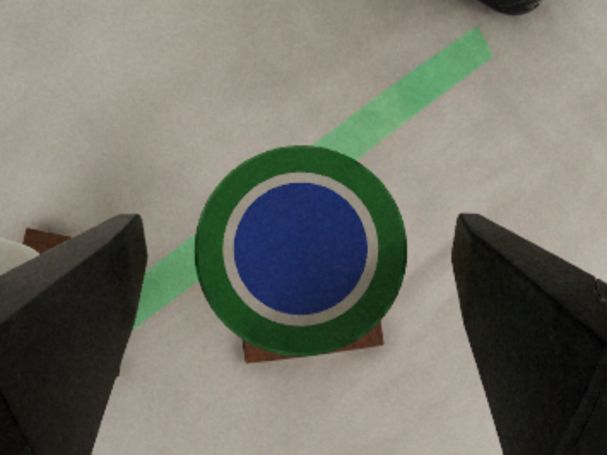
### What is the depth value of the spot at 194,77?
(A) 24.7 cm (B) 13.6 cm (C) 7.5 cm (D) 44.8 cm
(A) 24.7 cm

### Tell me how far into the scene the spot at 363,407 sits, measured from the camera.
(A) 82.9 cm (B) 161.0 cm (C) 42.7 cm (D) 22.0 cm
(D) 22.0 cm

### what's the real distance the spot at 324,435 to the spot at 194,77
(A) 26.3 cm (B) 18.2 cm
(B) 18.2 cm

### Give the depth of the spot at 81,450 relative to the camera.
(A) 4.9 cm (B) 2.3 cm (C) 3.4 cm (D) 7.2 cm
(D) 7.2 cm

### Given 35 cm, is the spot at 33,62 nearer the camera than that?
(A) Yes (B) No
(A) Yes

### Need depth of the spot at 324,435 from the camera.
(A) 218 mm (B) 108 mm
(A) 218 mm

